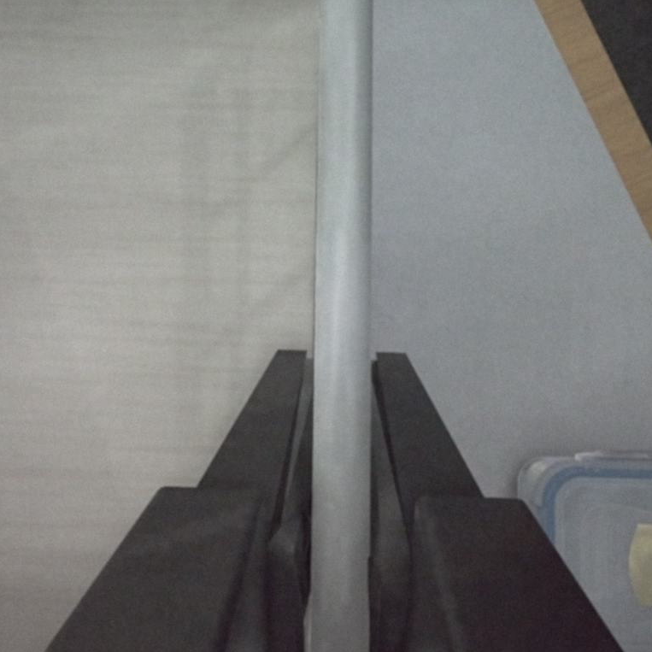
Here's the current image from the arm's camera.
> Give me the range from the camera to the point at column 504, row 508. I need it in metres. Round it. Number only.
0.03
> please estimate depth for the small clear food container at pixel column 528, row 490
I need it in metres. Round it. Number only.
0.26
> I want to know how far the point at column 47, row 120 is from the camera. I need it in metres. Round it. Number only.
0.09
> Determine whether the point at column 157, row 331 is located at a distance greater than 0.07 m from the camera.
Yes.
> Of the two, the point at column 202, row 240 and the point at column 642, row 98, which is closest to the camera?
point at column 202, row 240
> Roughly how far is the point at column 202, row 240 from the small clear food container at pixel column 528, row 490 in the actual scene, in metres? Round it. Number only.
0.24
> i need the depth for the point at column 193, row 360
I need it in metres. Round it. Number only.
0.09
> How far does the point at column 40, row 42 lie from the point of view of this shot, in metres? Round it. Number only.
0.09
